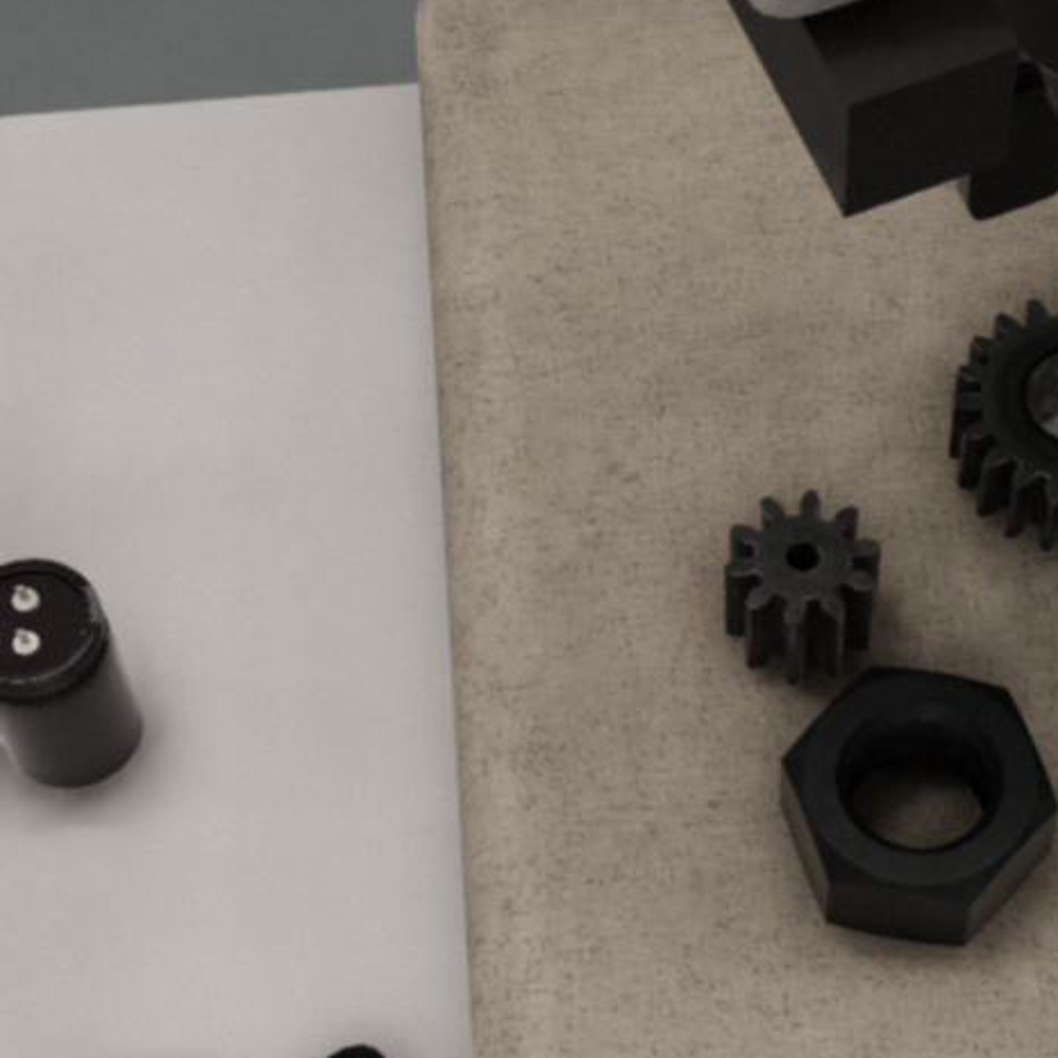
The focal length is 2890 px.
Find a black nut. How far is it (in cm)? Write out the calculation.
Pixel: (811, 786)
Opposite edges: (781, 786), (1055, 825)
Apparent size = √((1055 − 781)² + (825 − 786)²) = 277 px
True size ≈ 5.1 cm
Distance from the camera = focal length × true size ÷ apparent size = 2890 × 5.1 ÷ 277 = 53.2 cm
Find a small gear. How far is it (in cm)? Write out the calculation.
Pixel: (795, 559)
Opposite edges: (802, 497), (802, 673)
Apparent size = 673 − 497 = 176 px
True size ≈ 3.5 cm
Distance from the camera = focal length × true size ÷ apparent size = 2890 × 3.5 ÷ 176 = 57.5 cm
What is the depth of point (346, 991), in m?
0.592
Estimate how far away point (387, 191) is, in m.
0.684
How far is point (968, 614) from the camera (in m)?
0.577
